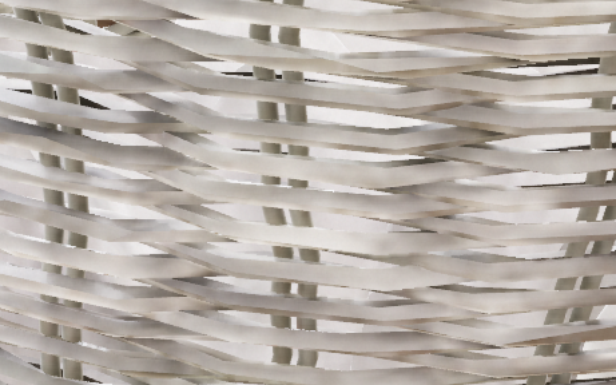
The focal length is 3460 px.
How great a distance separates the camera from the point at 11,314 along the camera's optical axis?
1.673 ft

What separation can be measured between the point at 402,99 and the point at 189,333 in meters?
0.05

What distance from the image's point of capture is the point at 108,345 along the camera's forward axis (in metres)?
0.51

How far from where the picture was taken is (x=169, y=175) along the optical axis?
417 millimetres

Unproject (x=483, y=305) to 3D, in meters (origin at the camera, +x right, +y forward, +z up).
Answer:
(0.021, 0.424, -0.014)

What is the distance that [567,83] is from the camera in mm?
403

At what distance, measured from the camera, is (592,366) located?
0.43 m

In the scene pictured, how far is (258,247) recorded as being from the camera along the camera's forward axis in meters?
0.54

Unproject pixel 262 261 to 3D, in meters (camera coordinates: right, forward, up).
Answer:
(-0.006, 0.421, -0.008)

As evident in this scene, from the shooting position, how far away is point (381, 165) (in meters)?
0.41

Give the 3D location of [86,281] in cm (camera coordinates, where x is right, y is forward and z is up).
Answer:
(-2.8, 43.3, -1.1)

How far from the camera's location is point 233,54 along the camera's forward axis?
39.9cm

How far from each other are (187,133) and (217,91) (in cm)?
1.1

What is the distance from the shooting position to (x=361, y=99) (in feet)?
1.32
